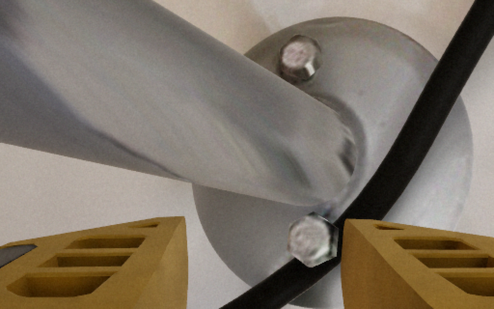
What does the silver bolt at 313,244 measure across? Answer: 11 millimeters
